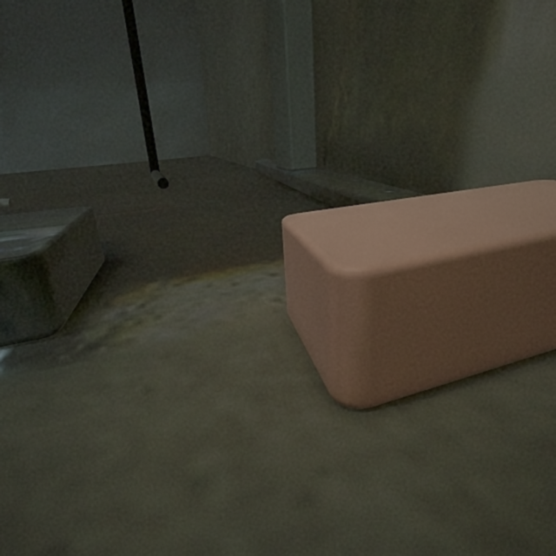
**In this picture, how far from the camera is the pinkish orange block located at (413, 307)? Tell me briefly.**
Looks like 15.4 centimeters.

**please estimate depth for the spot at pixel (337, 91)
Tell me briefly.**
Approximately 59.4 centimeters.

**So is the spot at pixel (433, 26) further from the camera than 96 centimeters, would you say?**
No

